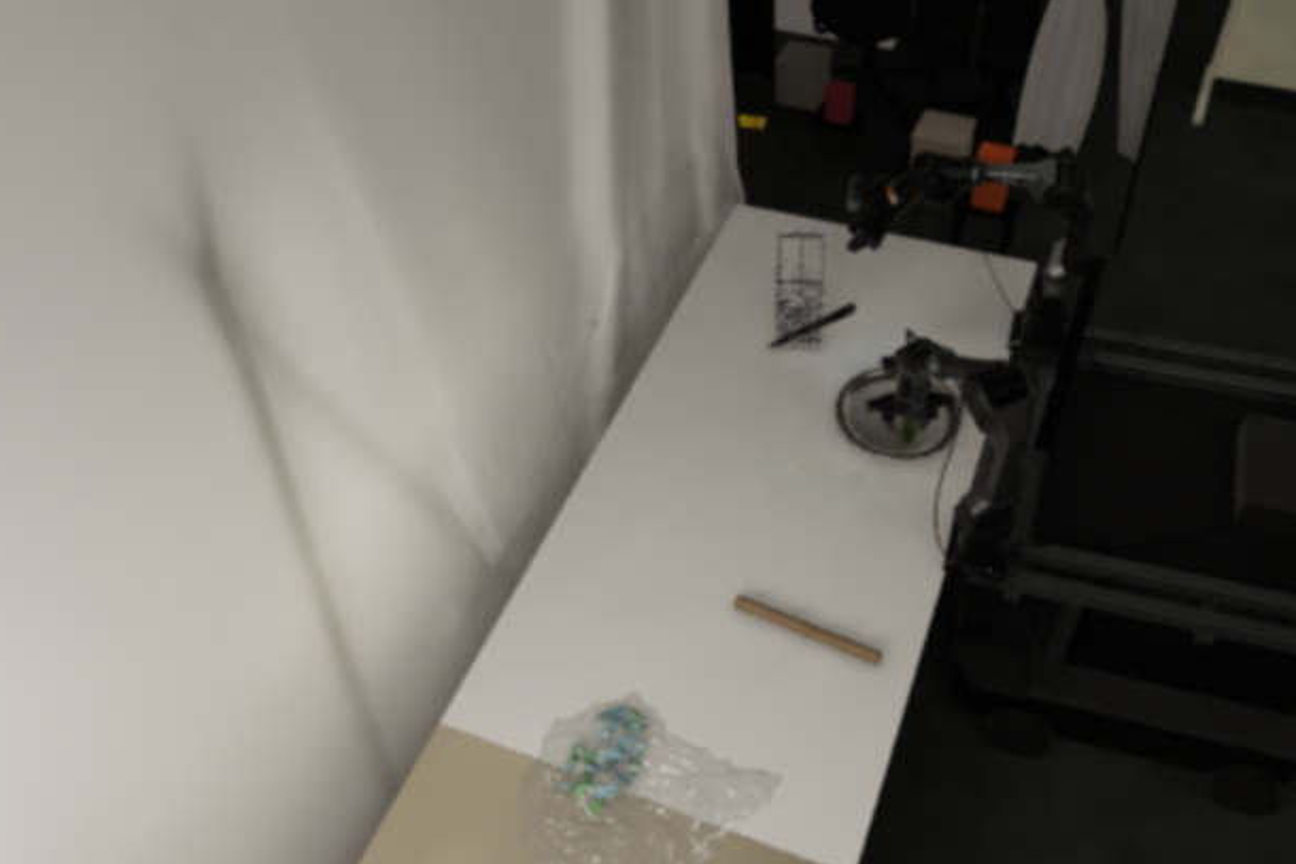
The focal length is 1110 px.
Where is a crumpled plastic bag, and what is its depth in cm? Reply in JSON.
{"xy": [585, 839], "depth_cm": 175.8}
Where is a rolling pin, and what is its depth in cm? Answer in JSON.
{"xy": [759, 608], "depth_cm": 200.9}
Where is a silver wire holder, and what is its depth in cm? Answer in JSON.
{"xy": [806, 315], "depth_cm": 252.0}
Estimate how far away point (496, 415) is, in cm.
207.6
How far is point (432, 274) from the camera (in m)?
1.747
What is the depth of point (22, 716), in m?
1.223
